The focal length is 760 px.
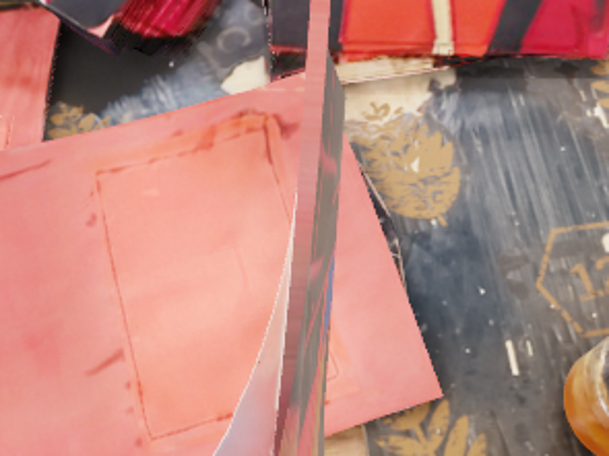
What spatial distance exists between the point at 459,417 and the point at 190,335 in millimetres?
150

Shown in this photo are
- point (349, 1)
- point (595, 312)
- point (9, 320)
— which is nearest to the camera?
point (9, 320)

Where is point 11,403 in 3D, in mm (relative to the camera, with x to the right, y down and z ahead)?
(-154, 92, 403)

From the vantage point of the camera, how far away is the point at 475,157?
47.7cm

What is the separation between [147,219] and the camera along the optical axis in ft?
1.45

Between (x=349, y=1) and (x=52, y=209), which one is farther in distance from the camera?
(x=349, y=1)

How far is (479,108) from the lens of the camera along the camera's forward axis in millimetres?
492

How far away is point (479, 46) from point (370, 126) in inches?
3.54

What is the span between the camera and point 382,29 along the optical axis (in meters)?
0.48

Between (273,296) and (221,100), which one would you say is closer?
(273,296)

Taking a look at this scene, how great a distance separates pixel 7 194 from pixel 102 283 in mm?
77

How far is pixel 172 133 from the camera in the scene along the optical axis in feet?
1.51

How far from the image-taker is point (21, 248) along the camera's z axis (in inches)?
16.81

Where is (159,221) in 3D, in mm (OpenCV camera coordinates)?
(-84, -4, 442)

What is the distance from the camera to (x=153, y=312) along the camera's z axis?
42.6 cm

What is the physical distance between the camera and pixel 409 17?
0.48 m

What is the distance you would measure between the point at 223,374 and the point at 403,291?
0.11 m

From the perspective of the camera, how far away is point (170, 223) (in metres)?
0.44

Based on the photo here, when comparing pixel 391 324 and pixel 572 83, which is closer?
pixel 391 324

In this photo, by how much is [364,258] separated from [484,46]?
0.17 metres

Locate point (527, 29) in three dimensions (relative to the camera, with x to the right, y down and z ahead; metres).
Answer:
(0.145, -0.129, 0.495)

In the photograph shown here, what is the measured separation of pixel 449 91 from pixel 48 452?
320mm

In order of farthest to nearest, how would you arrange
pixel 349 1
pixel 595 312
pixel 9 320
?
pixel 349 1 > pixel 595 312 > pixel 9 320
